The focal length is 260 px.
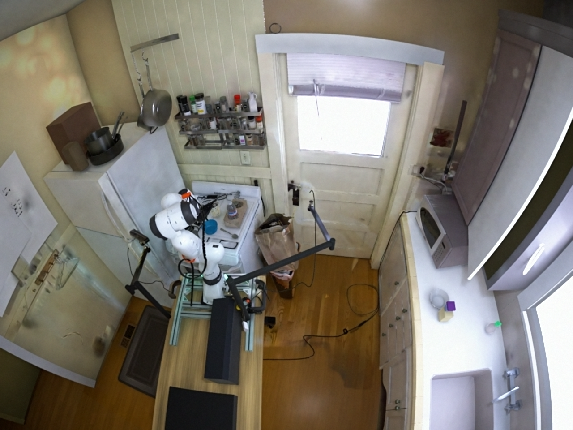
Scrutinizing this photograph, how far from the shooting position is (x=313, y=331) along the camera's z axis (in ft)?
7.13

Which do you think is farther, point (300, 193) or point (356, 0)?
point (300, 193)

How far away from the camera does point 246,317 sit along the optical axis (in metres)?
1.36

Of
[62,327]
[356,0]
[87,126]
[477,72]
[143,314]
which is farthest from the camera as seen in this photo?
[143,314]

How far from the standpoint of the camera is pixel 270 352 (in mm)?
2055

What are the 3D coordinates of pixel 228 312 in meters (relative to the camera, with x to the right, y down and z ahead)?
(-0.289, 0.489, 1.218)

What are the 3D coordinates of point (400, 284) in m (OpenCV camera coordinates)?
(0.852, 0.515, 1.757)

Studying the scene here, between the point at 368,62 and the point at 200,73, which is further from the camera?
the point at 200,73

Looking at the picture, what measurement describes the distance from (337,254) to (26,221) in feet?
9.40

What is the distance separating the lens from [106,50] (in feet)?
4.27

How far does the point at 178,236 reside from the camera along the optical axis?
1036 millimetres

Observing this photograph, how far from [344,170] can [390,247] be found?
840 millimetres

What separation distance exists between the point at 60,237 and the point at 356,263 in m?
2.81

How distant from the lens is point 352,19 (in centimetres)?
105.6

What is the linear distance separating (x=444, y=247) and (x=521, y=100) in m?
0.98

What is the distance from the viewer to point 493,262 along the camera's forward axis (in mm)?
1027

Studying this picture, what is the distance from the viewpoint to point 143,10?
1.09 m
